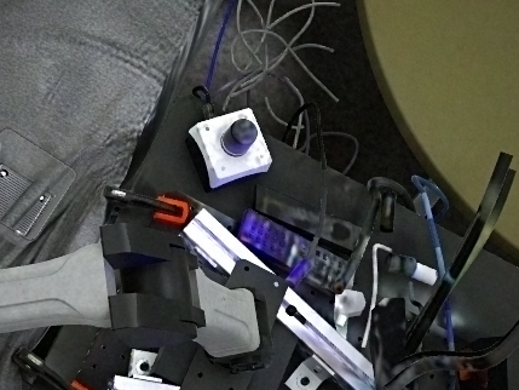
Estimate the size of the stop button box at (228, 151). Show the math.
Physical size ≈ 10.7 cm
Endpoints: (209, 103), (241, 182)
Size in pixels = sqrt((241 - 209)^2 + (182 - 103)^2) = 85 px
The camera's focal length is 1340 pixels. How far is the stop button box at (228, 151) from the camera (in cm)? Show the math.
Depth = focal length * physical size / size in pixels = 1340 * 10.7 / 85 = 168.7 cm
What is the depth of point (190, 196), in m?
1.65
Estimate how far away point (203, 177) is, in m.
1.64
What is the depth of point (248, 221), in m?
1.62
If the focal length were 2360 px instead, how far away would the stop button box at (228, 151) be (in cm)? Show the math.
Depth = focal length * physical size / size in pixels = 2360 * 10.7 / 85 = 297.1 cm
